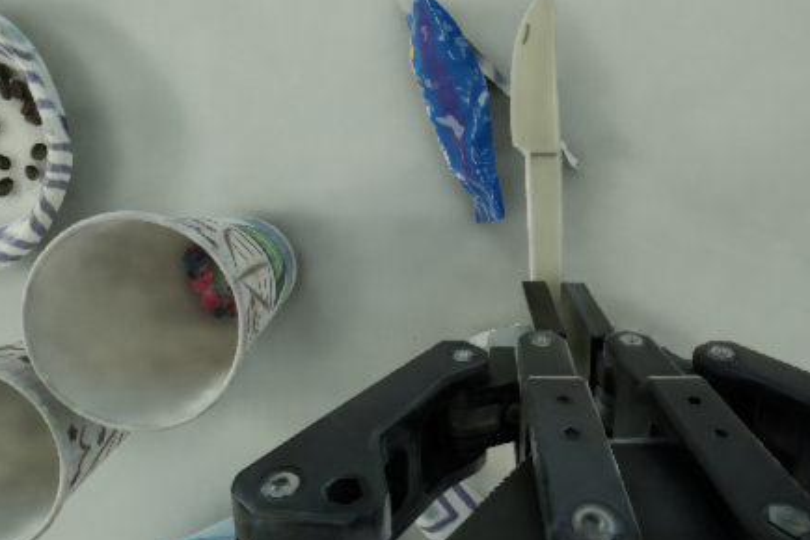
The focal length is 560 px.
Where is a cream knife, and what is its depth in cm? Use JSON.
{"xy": [533, 86], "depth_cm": 19.3}
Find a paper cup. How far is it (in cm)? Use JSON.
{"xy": [151, 356], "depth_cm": 27.0}
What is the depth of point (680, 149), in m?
0.324
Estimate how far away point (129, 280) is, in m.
0.275
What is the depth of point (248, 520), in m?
0.080
